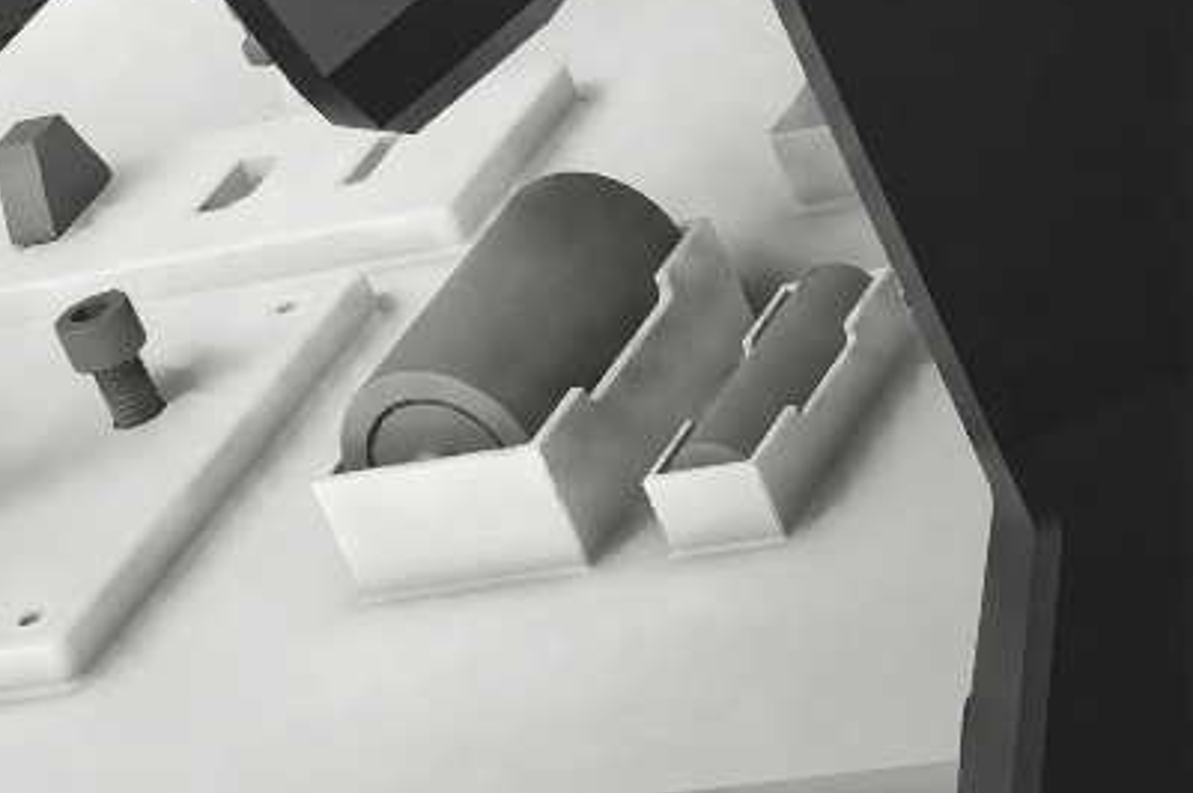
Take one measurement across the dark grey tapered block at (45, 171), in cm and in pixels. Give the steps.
Real span ≈ 1.9 cm
Edge pixels: (3, 214), (80, 137)
Span in the image = √((80 − 3)² + (214 − 137)²) = 109 px
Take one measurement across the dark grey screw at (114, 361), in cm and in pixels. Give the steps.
Real span ≈ 2.2 cm
Edge pixels: (83, 298), (146, 423)
Span in the image = √((146 − 83)² + (423 − 298)²) = 140 px
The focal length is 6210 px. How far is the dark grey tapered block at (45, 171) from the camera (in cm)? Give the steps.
Depth = focal length × real span ÷ span in the image = 6210 × 1.9 ÷ 109 = 108.2 cm
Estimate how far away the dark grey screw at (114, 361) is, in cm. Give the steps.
Depth = focal length × real span ÷ span in the image = 6210 × 2.2 ÷ 140 = 97.6 cm
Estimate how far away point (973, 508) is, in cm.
84.4
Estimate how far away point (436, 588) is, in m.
0.89
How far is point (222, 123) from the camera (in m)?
1.10
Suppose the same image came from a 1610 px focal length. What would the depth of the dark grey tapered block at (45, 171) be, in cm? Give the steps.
Depth = focal length × real span ÷ span in the image = 1610 × 1.9 ÷ 109 = 28.1 cm
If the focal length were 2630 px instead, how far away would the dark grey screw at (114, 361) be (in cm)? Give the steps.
Depth = focal length × real span ÷ span in the image = 2630 × 2.2 ÷ 140 = 41.3 cm
